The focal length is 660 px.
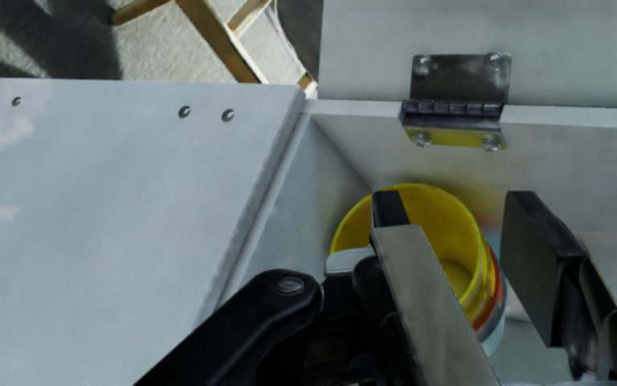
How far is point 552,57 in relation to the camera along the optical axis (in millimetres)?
265

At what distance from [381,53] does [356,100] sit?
25 mm

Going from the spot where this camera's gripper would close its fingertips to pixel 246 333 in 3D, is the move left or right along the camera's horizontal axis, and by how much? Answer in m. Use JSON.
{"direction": "left", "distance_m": 0.047}

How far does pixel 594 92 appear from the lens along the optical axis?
0.840ft

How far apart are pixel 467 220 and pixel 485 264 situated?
3.5 cm

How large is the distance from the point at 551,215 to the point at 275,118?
18.7 centimetres

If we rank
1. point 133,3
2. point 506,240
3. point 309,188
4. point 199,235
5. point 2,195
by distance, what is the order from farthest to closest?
1. point 133,3
2. point 2,195
3. point 309,188
4. point 199,235
5. point 506,240

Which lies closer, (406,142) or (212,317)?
(212,317)

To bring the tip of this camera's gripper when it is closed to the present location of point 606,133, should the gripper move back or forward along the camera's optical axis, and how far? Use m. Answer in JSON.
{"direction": "forward", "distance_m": 0.078}

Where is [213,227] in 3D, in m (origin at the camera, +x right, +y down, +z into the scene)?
(-0.043, 0.016, 0.301)

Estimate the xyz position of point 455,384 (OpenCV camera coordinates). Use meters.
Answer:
(0.018, 0.024, 0.081)

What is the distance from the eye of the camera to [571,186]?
0.293m

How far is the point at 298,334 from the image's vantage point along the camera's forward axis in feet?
0.390

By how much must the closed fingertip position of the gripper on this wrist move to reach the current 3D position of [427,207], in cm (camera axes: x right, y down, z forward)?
(2.7, -0.1, 18.4)

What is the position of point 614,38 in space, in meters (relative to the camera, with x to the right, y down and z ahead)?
(0.116, -0.059, 0.251)

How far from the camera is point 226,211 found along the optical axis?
11.92 inches

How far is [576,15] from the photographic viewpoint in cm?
25.9

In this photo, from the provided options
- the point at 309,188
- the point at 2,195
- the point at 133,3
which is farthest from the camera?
the point at 133,3

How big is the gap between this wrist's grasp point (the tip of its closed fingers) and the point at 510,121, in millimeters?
112

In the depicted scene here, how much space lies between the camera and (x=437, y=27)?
0.293 metres

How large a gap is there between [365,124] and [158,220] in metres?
0.110

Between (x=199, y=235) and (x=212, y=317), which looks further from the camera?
(x=199, y=235)

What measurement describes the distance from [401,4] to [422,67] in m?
0.033

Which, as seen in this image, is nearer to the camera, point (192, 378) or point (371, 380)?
point (192, 378)

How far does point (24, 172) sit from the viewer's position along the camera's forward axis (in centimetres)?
39.8

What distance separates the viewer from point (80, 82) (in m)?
0.418
